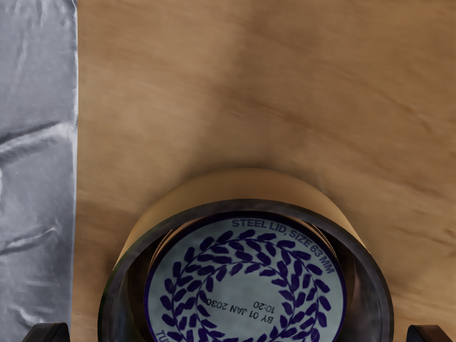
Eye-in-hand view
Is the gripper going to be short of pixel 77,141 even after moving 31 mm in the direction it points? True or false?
false

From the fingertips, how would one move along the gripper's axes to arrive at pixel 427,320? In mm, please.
67 mm to the right, 15 mm down and 18 mm forward

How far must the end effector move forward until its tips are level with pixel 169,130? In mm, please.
20 mm

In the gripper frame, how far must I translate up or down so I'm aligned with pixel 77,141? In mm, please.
48 mm up

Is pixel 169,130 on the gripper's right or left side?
left

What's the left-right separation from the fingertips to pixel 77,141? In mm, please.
49 mm to the left

